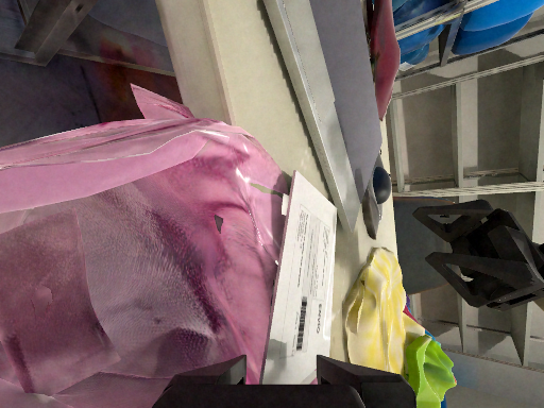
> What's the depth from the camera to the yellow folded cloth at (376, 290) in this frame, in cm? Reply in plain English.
Maybe 36.7 cm.
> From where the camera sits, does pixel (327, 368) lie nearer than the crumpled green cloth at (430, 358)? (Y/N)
Y.
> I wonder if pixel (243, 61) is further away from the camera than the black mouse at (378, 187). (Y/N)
N.
